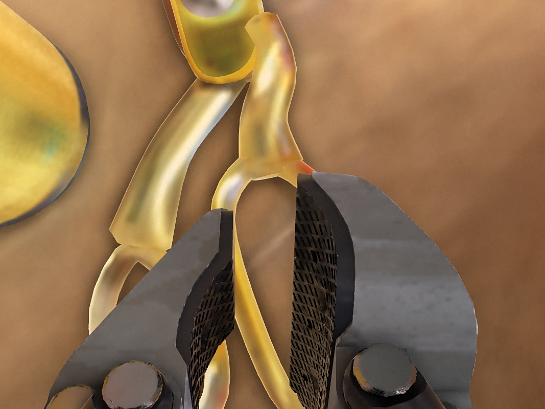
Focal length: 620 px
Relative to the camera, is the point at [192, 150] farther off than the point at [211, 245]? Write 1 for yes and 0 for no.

1

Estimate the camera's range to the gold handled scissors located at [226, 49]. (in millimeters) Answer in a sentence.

The gold handled scissors located at [226, 49] sit about 144 millimeters away.

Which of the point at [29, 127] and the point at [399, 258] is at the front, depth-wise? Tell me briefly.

The point at [399, 258], by the look of it.

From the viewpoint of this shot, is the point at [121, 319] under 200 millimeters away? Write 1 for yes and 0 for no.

1

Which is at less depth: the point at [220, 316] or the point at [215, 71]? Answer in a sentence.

The point at [220, 316] is in front.

